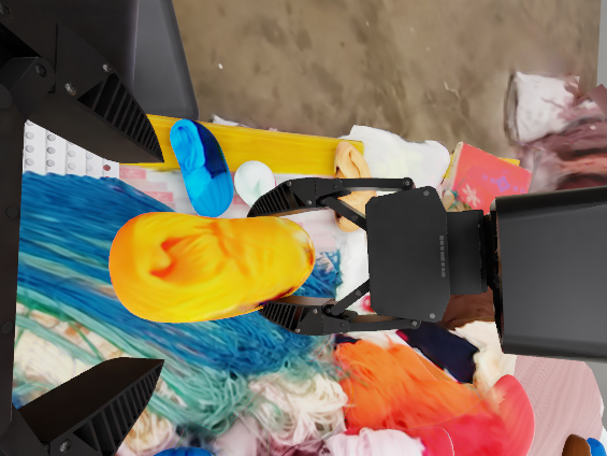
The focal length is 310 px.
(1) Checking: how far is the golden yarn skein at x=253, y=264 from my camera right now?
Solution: Roughly 0.227 meters.
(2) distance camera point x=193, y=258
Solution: 0.207 meters or so.
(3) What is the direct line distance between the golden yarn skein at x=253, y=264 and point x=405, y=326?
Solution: 0.115 meters
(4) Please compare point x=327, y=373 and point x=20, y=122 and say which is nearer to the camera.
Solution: Point x=20, y=122 is closest.
